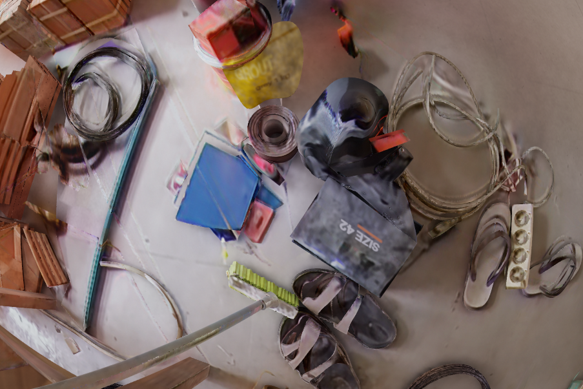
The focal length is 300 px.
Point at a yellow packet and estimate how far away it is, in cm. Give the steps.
Location: (279, 59)
Endpoints: (238, 98), (302, 42)
Apparent span = √((302 − 238)² + (98 − 42)²) = 85 px
Actual span ≈ 17.5 cm
Depth = focal length × actual span / apparent span = 300 × 17.5 / 85 = 61.8 cm
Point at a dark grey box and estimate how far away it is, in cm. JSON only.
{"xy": [369, 253], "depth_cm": 50.1}
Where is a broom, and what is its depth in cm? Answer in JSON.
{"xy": [277, 302], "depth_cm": 54.9}
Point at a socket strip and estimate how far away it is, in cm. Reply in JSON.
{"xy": [523, 234], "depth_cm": 52.9}
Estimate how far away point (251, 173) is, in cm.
65.3
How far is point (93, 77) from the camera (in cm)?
78.0
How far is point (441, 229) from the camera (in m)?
0.575
